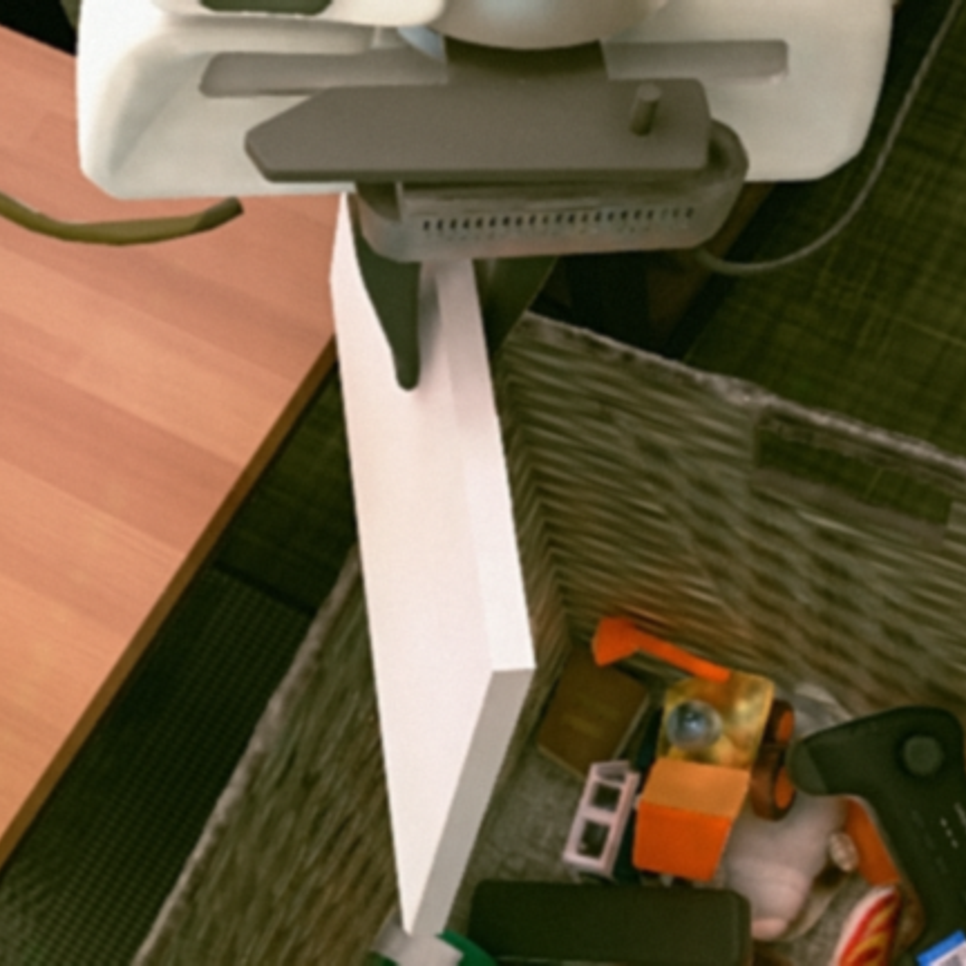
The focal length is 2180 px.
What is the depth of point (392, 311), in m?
0.612
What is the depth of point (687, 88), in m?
0.488
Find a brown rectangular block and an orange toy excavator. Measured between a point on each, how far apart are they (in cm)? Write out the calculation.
Brown rectangular block: pixel (573, 723), depth ≈ 130.8 cm
Orange toy excavator: pixel (701, 763), depth ≈ 117.3 cm
Gap in the image plane ≈ 5.2 cm
Depth gap = 130.8 - 117.3 = 13.5 cm
Straight-line distance = sqrt(gap in the image plane^2 + depth gap^2) = sqrt(5.2^2 + 13.5^2) = 14.5 cm
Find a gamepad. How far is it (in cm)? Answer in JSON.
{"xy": [915, 785], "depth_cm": 114.9}
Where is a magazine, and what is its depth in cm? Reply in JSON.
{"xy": [410, 477], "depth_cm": 67.2}
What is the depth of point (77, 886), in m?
1.185
